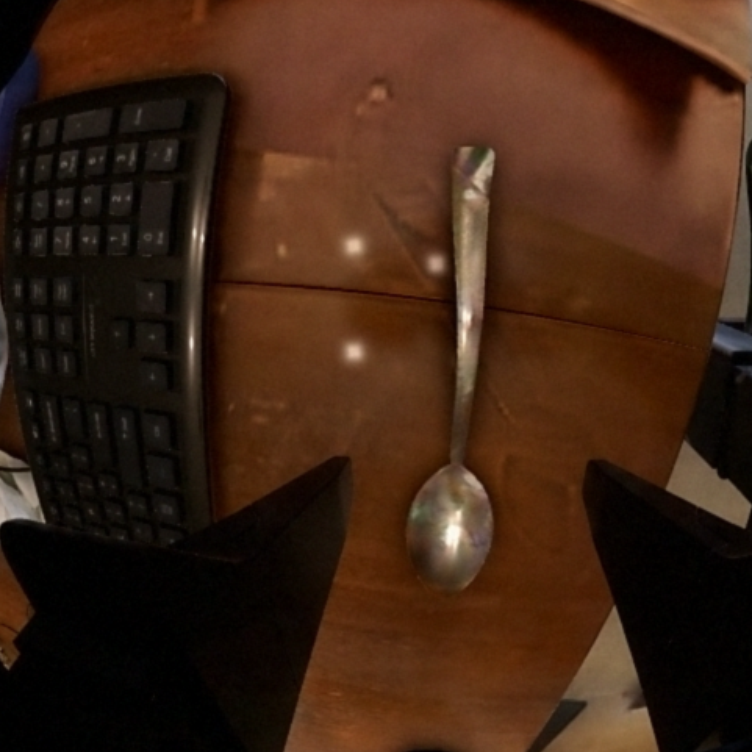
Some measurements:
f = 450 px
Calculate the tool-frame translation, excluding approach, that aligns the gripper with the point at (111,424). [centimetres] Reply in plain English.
To line the gripper up with the point at (111,424) in its own frame, it should move 18.0 centimetres to the left and 2.4 centimetres down.
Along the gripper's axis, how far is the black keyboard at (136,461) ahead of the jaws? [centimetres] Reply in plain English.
The forward offset of the black keyboard at (136,461) from the gripper's fingertips along the tool axis is 7.8 centimetres.
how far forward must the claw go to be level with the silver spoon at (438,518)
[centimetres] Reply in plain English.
The approach depth from the fingertips to the silver spoon at (438,518) is about 8.8 centimetres.
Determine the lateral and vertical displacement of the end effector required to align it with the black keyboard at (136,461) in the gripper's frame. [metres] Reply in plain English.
Aligning the claw with the black keyboard at (136,461) in the gripper's frame takes 0.167 metres to the left and 0.044 metres down.
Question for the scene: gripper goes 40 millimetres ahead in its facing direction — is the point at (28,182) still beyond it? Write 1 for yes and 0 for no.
1
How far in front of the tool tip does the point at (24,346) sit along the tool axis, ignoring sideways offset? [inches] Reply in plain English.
Counting only the direction the gripper points, the point at (24,346) is ahead of the jaw tips by 2.9 inches.
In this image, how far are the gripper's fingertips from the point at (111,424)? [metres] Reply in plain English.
From the fingertips, the distance to the point at (111,424) comes to 0.199 metres.
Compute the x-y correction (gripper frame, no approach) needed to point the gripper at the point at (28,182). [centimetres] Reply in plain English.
The in-plane displacement from the gripper axis to the point at (28,182) amounts to 21.8 centimetres to the left and 11.3 centimetres up.
